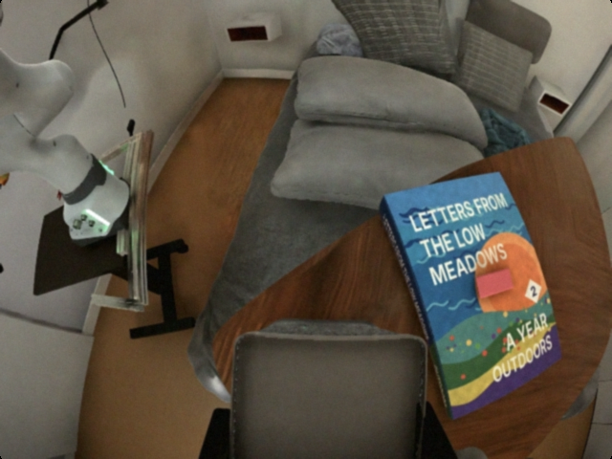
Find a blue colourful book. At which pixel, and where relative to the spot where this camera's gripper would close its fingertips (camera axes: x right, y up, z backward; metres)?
(507,349), offset (0.190, -0.039, -0.092)

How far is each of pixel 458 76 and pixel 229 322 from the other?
148.6cm

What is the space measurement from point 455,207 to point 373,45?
1.228 metres

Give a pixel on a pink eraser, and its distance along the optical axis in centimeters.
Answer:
[497, 284], 20.1 centimeters

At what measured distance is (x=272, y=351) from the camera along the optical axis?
94mm

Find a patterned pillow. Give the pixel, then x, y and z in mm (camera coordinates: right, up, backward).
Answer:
(497,60), at (1028, 905, -932)

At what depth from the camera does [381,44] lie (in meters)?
1.029

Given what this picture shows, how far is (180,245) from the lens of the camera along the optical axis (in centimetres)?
120.5

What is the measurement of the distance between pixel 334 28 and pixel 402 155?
1.073 meters

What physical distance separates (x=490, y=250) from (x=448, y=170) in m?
0.518

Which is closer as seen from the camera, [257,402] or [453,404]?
[257,402]

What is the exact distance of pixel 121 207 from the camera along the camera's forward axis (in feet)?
1.730

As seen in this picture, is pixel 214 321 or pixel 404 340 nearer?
pixel 404 340

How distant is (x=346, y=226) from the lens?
79.2cm

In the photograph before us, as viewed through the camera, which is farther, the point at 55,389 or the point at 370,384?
the point at 55,389

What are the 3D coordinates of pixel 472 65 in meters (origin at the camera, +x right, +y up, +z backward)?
(0.877, 0.862, -0.993)

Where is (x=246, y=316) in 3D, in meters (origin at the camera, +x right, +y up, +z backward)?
(-0.061, -0.090, -0.254)

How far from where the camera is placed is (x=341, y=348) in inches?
3.68

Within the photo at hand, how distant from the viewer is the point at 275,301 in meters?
0.260

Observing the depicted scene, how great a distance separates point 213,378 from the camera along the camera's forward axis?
2.067 feet
